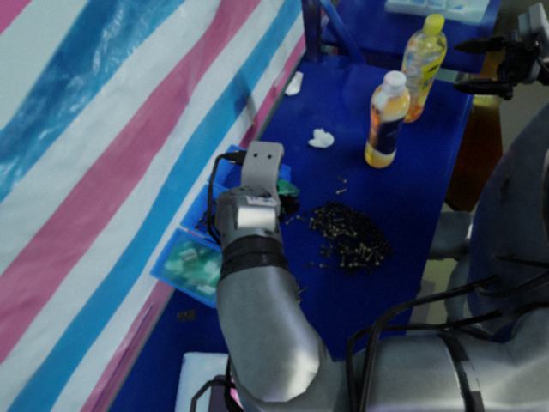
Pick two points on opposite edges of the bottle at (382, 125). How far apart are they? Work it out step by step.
Real span ≈ 5.0 cm
Endpoints: (369, 124), (401, 128)
Apparent span = √((401 - 369)² + (128 - 124)²) = 32 px
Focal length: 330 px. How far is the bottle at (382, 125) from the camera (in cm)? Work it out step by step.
Depth = focal length · real span / apparent span = 330 · 5.0 / 32 = 51.6 cm
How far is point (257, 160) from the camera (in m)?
0.441
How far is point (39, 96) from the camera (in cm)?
35.3
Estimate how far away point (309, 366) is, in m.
0.215
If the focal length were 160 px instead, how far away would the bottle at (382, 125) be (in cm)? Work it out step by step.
Depth = focal length · real span / apparent span = 160 · 5.0 / 32 = 25.0 cm
